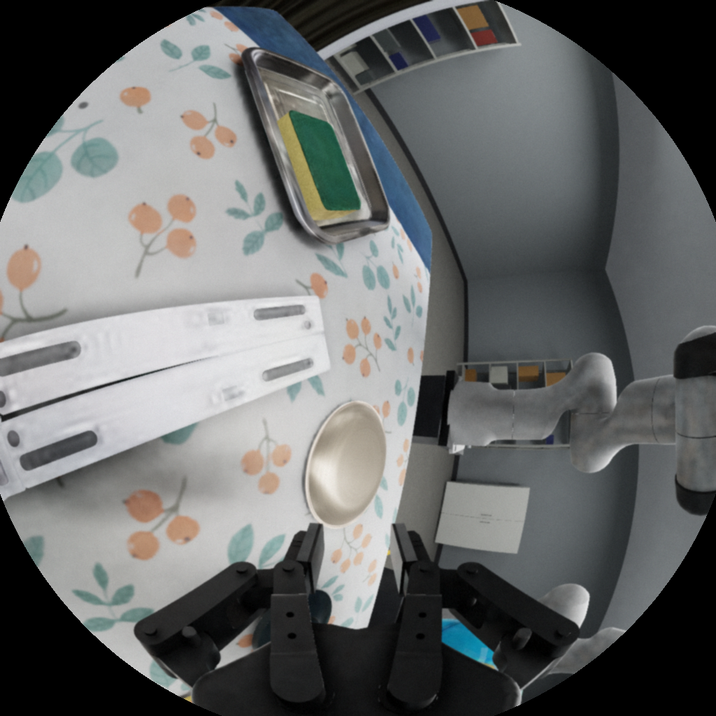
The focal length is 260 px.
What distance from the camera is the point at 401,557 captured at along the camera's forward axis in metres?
0.090

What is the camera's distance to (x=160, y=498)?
0.104 m

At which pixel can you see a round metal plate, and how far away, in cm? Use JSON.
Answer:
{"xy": [349, 445], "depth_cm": 23.5}

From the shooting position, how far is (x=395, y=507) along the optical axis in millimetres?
341

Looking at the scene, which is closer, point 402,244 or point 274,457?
point 274,457

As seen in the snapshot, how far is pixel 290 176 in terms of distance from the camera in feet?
0.552

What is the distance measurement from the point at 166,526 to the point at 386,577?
59.4 cm

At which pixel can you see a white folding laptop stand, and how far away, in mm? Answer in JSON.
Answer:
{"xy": [246, 349], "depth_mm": 147}

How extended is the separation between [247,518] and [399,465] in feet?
0.810

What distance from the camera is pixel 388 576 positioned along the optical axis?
0.485m

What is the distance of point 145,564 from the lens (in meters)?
0.083

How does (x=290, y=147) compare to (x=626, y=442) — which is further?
(x=626, y=442)

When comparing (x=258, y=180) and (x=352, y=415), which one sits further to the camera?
(x=352, y=415)

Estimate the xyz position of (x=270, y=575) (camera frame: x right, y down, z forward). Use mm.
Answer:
(-36, 89, 78)

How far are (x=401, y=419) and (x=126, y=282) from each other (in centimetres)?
34.5

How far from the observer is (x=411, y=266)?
0.423 metres

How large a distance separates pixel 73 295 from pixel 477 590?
0.214 meters

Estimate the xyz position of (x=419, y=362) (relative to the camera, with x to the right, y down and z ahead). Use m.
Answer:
(0.102, 0.007, 0.427)

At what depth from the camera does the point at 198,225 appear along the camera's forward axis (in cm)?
13.2
